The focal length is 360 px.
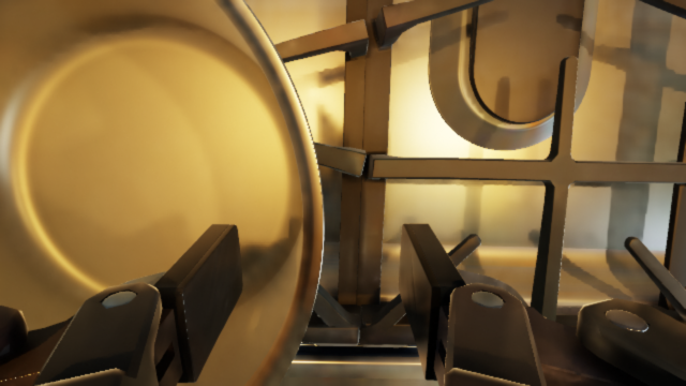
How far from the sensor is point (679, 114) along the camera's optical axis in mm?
268

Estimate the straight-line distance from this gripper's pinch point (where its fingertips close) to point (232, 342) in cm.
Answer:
7.2

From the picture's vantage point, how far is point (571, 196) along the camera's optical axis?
27.5 cm

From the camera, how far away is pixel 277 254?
0.19m

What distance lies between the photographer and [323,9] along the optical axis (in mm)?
256

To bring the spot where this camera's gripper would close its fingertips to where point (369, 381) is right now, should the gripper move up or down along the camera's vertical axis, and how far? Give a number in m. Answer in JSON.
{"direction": "down", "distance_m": 0.104}

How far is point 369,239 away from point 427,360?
0.521ft

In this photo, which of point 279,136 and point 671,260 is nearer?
point 279,136

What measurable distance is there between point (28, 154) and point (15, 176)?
1.3 cm

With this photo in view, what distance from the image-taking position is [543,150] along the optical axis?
270mm

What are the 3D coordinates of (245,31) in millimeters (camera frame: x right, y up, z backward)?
(-23, 38, -84)

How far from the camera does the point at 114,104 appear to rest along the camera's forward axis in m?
0.18

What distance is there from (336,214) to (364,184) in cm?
5.7

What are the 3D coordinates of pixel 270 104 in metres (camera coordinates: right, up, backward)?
(-0.037, 0.046, -0.184)

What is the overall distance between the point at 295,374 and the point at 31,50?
0.728 ft

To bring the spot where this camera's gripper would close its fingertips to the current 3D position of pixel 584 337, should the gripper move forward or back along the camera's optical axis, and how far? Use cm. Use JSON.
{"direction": "back", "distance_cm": 5.4}

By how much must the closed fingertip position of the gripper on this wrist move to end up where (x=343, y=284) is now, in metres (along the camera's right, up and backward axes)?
(0.007, -0.043, -0.127)

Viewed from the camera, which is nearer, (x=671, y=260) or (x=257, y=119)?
(x=257, y=119)

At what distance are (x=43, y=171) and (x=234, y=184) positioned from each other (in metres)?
0.10

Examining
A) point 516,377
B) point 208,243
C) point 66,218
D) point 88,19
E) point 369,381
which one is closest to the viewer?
point 516,377

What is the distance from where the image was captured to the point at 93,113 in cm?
18.4

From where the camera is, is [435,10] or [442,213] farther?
[442,213]

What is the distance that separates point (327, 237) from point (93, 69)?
17.8 cm

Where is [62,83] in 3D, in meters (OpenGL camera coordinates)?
(-0.143, 0.056, -0.182)

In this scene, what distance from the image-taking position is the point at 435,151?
270 mm

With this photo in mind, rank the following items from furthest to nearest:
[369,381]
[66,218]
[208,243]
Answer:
[369,381] → [66,218] → [208,243]

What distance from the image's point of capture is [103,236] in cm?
19.2
